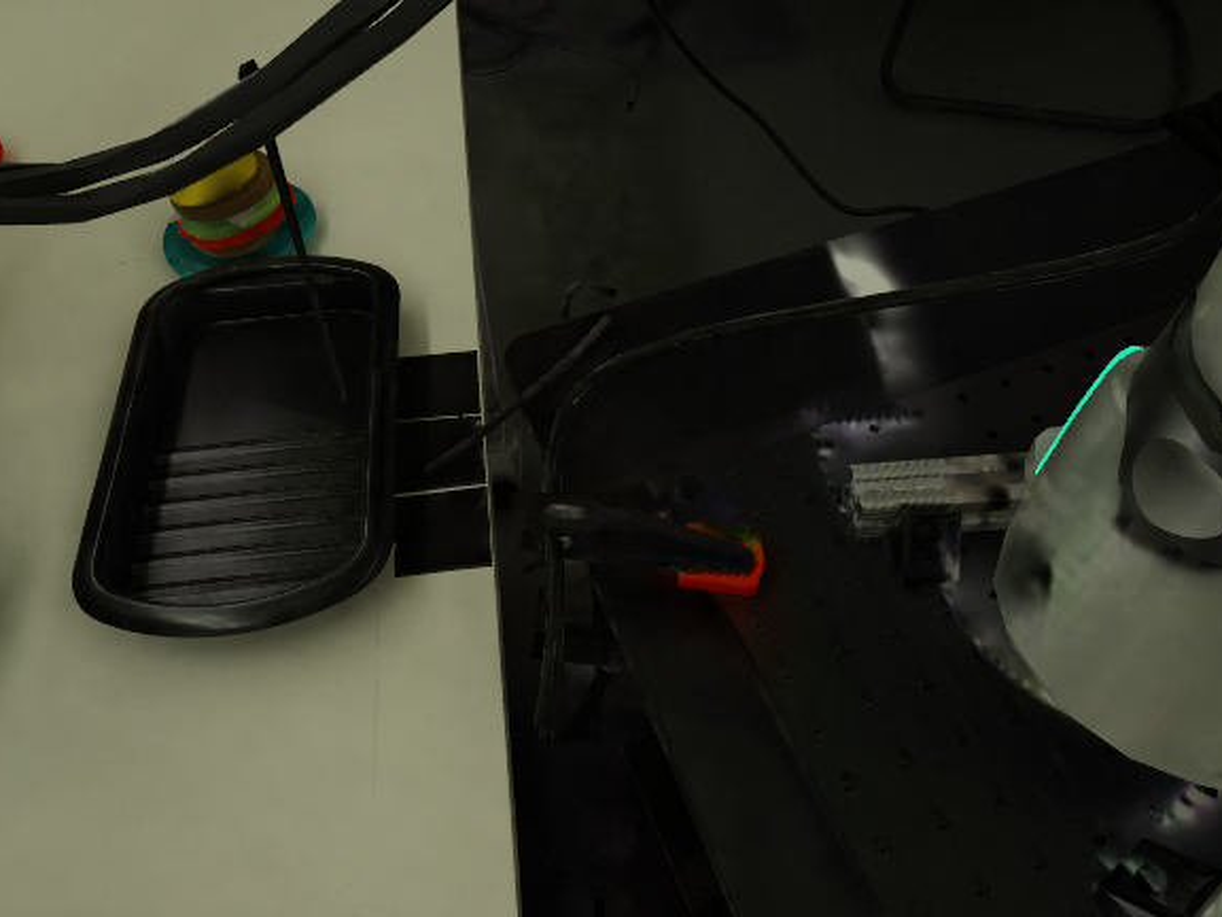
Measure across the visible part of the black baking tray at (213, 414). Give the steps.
Real span ≈ 15.3 cm
Edges: (106, 442), (394, 450)
Span in the image = √((394 − 106)² + (450 − 442)²) = 288 px
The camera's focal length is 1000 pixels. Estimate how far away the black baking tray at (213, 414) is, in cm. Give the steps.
Distance = focal length × real span / span in the image = 1000 × 15.3 / 288 = 53.1 cm
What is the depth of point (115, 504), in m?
0.501
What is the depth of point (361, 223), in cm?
67.4
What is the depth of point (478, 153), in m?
2.029
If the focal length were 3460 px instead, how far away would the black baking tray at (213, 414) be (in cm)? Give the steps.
Distance = focal length × real span / span in the image = 3460 × 15.3 / 288 = 183.8 cm
